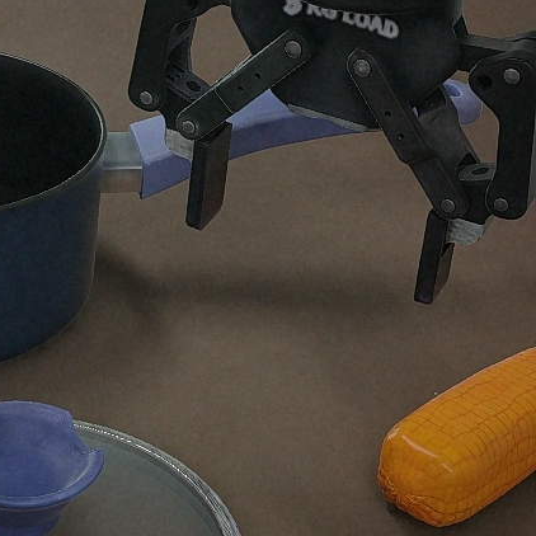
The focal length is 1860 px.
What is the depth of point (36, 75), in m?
0.888
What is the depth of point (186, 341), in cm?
84.2
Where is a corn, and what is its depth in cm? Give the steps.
Location: (451, 470)
Opposite edges: (441, 393), (505, 491)
Apparent size = sqrt((505 - 441)^2 + (491 - 393)^2) = 117 px
Physical size ≈ 4.6 cm
Depth = focal length * physical size / apparent size = 1860 * 4.6 / 117 = 73.1 cm
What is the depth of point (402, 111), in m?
0.628
